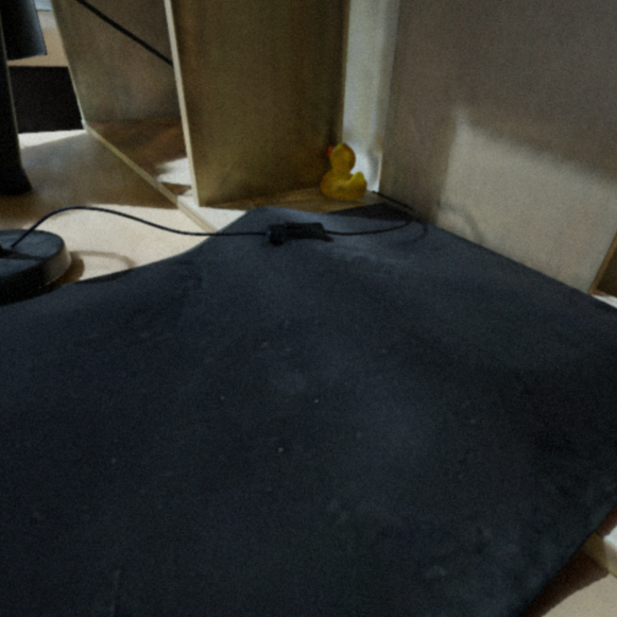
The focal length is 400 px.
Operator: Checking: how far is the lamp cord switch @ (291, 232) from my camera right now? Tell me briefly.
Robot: 15.7 inches.
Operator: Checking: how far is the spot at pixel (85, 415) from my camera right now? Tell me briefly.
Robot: 10.4 inches.
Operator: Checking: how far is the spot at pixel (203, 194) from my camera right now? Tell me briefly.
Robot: 20.5 inches.
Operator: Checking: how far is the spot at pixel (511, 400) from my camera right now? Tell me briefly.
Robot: 9.6 inches.
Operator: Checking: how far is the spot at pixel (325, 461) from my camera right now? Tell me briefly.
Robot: 9.1 inches.
